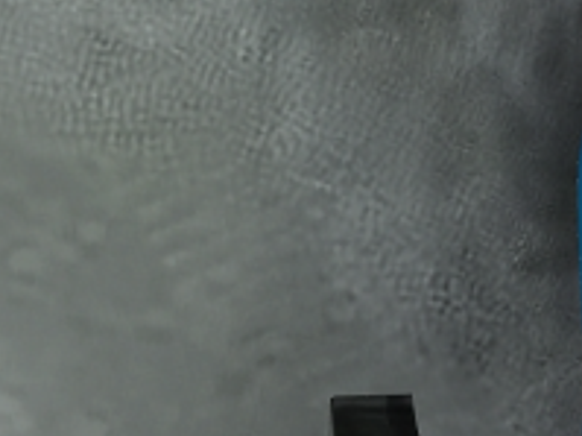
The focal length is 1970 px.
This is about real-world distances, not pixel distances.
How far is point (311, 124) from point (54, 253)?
0.034 m

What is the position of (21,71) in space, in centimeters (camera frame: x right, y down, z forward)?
(-3.2, -1.7, 23.1)

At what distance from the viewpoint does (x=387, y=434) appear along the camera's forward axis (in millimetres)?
157

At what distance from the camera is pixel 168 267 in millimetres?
234

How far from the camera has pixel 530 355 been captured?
237 mm

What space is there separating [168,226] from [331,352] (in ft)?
0.081

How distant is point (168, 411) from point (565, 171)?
0.055 m

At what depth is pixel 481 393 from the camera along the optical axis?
23.7cm

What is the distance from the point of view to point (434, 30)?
0.233 metres

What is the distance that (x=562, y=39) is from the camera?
0.766ft

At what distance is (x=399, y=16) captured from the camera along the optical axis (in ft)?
0.763

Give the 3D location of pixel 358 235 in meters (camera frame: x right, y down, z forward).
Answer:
(0.008, 0.002, 0.235)

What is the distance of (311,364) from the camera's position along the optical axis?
236 millimetres

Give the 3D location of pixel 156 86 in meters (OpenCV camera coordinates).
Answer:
(-0.016, -0.015, 0.232)

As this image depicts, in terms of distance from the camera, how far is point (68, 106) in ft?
0.761

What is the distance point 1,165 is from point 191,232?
2.4cm
